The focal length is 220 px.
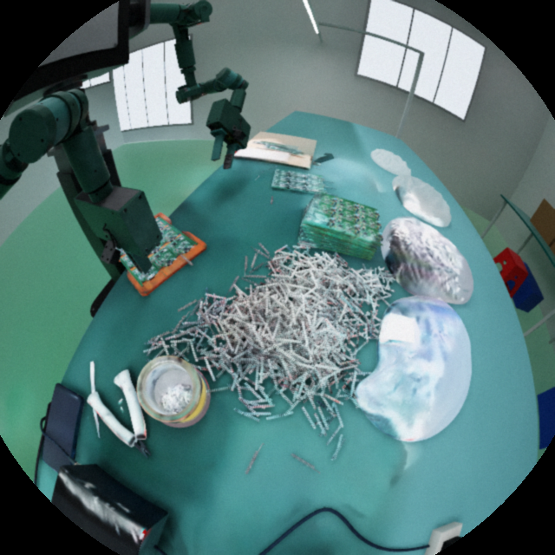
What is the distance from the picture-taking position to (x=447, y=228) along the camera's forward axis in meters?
0.680

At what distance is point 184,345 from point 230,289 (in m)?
0.138

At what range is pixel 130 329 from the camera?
1.094ft

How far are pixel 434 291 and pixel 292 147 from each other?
87.8 centimetres

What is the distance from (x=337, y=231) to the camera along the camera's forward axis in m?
0.458

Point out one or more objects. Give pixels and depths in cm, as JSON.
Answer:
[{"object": "plastic bag", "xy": [425, 401], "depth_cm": 27.7}, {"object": "yellow cylinder", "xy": [174, 379], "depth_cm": 28.6}]

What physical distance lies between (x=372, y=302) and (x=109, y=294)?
0.545 meters

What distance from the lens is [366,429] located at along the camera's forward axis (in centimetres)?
26.8

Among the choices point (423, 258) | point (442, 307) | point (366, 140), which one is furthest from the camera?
point (366, 140)

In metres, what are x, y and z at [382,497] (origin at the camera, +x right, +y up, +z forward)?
(0.164, -0.342, 0.189)

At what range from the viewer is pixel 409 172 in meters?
0.962

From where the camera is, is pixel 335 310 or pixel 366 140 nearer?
pixel 335 310

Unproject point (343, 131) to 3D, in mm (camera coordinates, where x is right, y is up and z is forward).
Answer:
(532, 1171, 1438)

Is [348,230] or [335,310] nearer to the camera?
[335,310]

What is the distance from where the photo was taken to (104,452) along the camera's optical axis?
18.9cm

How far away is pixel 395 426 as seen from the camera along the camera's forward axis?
0.255 meters

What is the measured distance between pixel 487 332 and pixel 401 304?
13.16 inches

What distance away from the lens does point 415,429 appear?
0.247 meters
